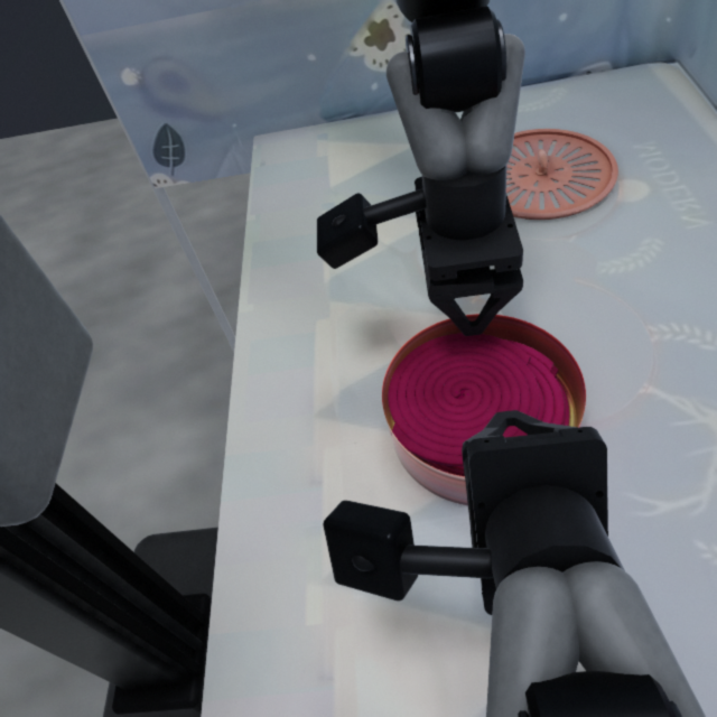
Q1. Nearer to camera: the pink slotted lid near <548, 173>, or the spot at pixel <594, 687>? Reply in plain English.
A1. It's the spot at pixel <594, 687>.

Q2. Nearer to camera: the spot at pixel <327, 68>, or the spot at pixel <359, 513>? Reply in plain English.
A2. It's the spot at pixel <359, 513>.

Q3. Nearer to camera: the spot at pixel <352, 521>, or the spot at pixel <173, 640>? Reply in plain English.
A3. It's the spot at pixel <352, 521>.

